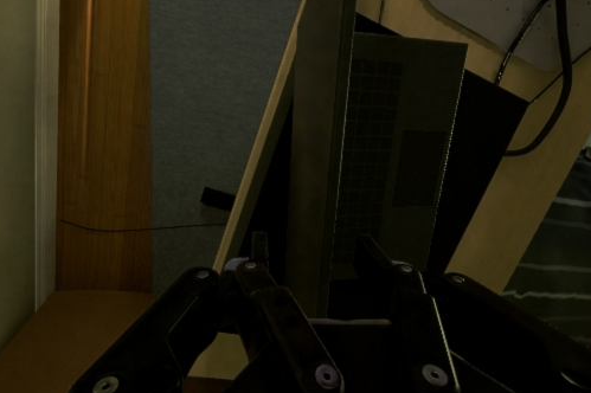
Of the point at <381, 92> and the point at <404, 231>, the fingers are closer to the point at <381, 92>.
Relative to the jaws, the side-to-side position of the laptop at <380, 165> is 13.2 cm right.
The lateral and vertical move bringing the gripper in line with the point at <479, 111> is 28.9 cm right and 8.3 cm up.
In the eye-in-hand camera, the up/down gap between the gripper's aim and the laptop is 1.1 cm up.
The remaining forward travel before the fingers are even with the laptop is 22.6 cm.
